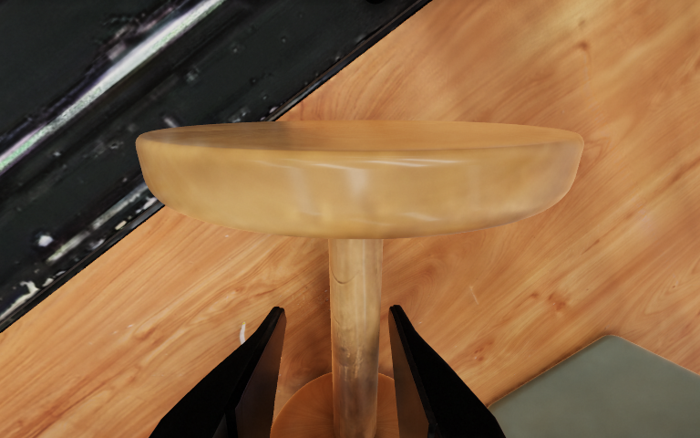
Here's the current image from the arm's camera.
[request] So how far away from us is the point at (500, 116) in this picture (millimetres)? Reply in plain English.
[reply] Estimated at 216 mm.
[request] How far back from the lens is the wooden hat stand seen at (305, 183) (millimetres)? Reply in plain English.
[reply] Roughly 52 mm.
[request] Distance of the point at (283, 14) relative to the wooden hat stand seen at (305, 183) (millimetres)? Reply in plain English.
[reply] That's roughly 164 mm.
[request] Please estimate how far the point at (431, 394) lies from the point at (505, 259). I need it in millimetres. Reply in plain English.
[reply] 185 mm or so.
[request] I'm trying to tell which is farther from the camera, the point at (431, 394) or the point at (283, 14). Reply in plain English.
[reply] The point at (283, 14) lies farther out.
